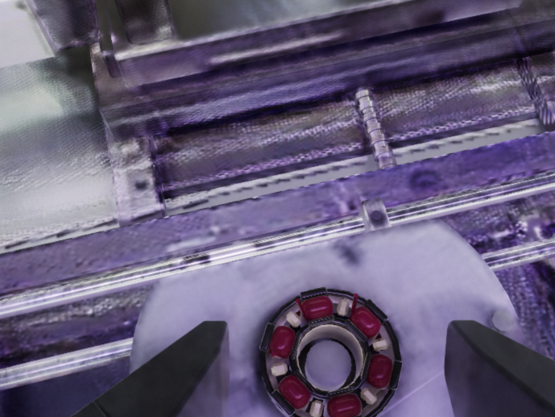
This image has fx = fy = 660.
how far away is point [320, 385] from the camera in this shot
A: 130 millimeters B: 43 millimeters C: 74 millimeters
A: 130 millimeters
Please report the distance between the lens and point [503, 39].
A: 1748 millimeters B: 926 millimeters C: 260 millimeters D: 491 millimeters
D: 491 millimeters
which of point [492, 6] and point [287, 348] does the camera see from farther away
A: point [287, 348] B: point [492, 6]
B: point [492, 6]
I want the one farther from the camera, point [366, 206] or point [471, 10].
A: point [471, 10] B: point [366, 206]
A: point [471, 10]
Point [330, 0]: less than 870 millimeters from camera?
A: Yes B: No
A: Yes
So how far is point [366, 206] from point [471, 10]?
A: 115 millimeters B: 509 millimeters C: 242 millimeters
C: 242 millimeters
